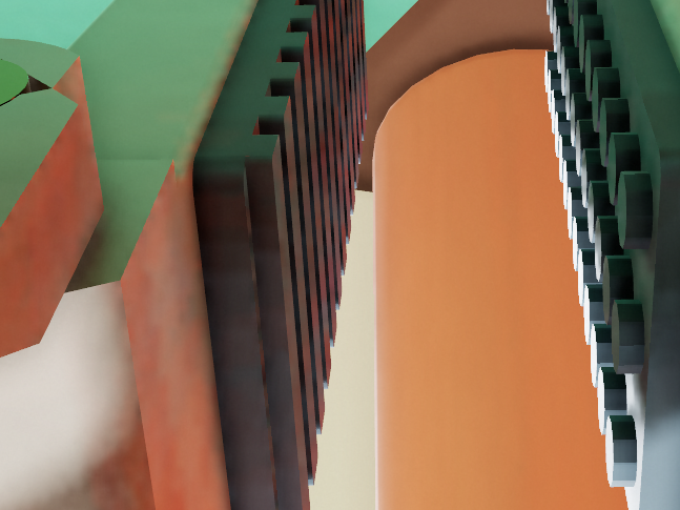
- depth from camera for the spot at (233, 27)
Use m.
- That's 0.065 m.
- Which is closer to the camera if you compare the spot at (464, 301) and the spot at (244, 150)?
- The spot at (244, 150) is closest.
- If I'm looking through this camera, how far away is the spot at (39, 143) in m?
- Somewhere near 0.039 m.
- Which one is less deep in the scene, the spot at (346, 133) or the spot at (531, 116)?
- The spot at (346, 133) is closest.
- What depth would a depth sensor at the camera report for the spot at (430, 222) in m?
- Estimated at 0.167 m.
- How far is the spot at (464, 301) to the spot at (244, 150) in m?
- Approximately 0.107 m.
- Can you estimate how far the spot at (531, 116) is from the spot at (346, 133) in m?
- ~0.085 m
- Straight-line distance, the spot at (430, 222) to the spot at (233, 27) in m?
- roughly 0.104 m
